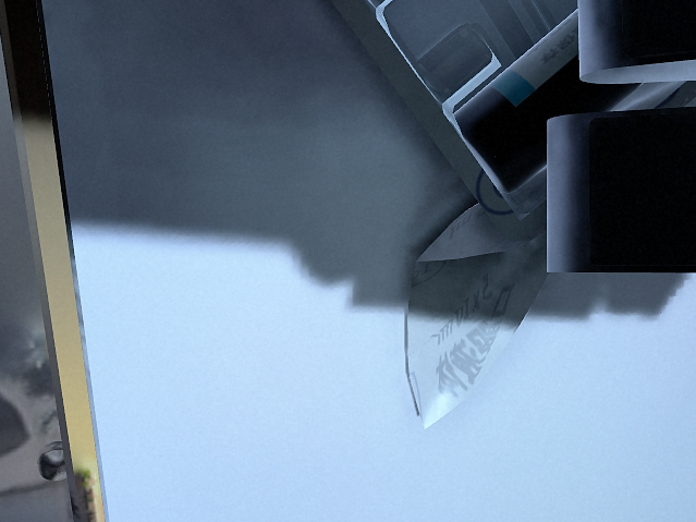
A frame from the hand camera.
1. How far would I have to move to get from pixel 402,352 to pixel 206,203 in a straight line? Answer in m. A rough figure will do. Format: JSON
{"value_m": 0.05}
2. What distance separates pixel 175,152 from the camera? Answer in m. A rough figure will do. Format: JSON
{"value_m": 0.16}
3. Report the depth value at pixel 282,325. Answer in m. A rough figure will do. Format: JSON
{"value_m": 0.18}
4. whether pixel 125,245 is farther from the viewer than pixel 559,400
Format: JSON
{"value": false}
5. Where along the depth axis is pixel 587,209, counting from the camera? Answer in m. A rough figure will do. Format: JSON
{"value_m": 0.13}
6. Let me know the depth of pixel 206,203. Answer in m. A rough figure will do. Format: JSON
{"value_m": 0.17}
7. How far does pixel 402,352 lie from the point of view of this shot? Answer in m. A rough figure will do. Format: JSON
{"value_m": 0.20}
